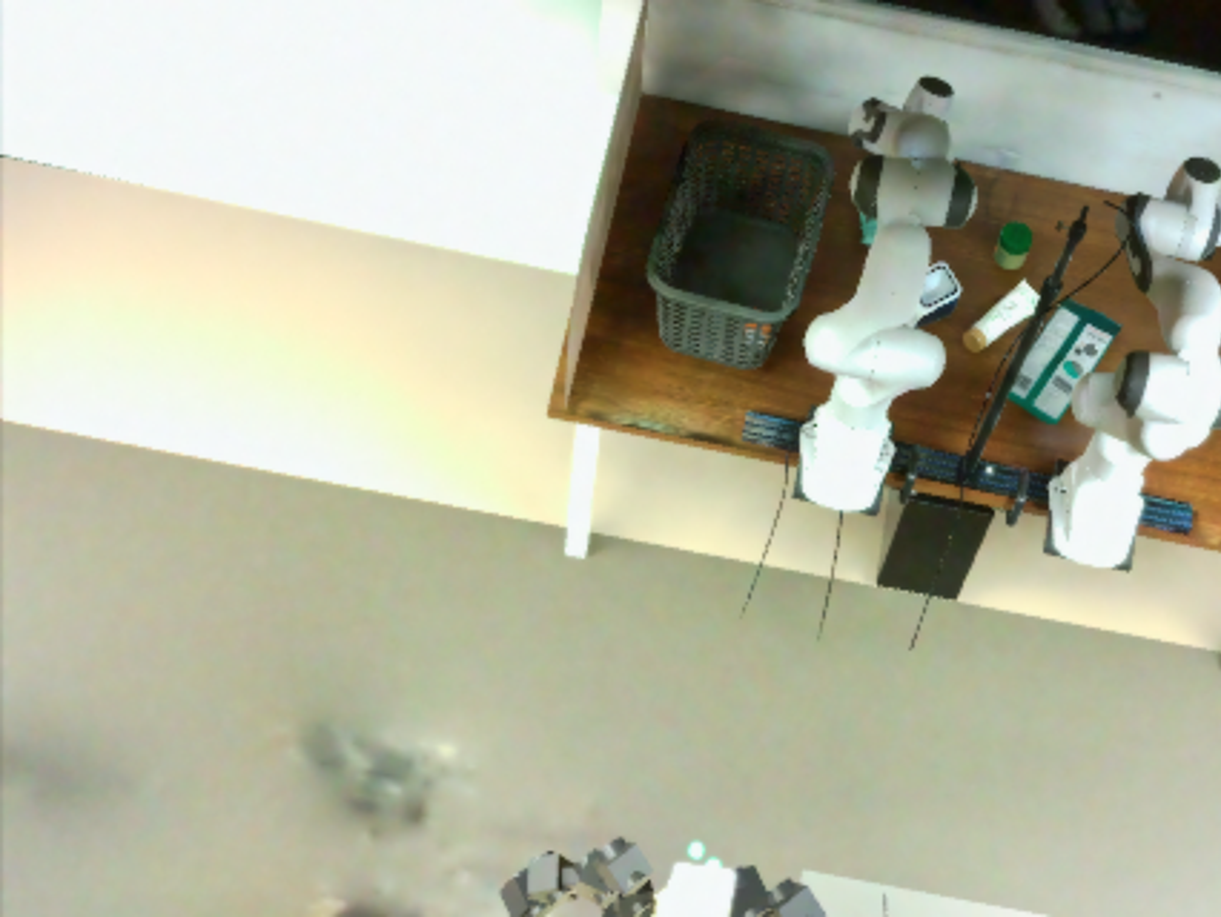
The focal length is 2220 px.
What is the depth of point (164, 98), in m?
5.084
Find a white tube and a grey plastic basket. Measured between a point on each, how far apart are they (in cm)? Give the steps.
White tube: at (1021, 308), depth: about 456.4 cm
Grey plastic basket: at (697, 313), depth: about 425.4 cm
Gap in the image plane: about 66.3 cm
Depth gap = 456.4 - 425.4 = 31.0 cm
Straight-line distance = sqrt(gap in the image plane^2 + depth gap^2) = sqrt(66.3^2 + 31.0^2) = 73.2 cm
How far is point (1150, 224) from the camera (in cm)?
393.0
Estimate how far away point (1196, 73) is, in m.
4.444
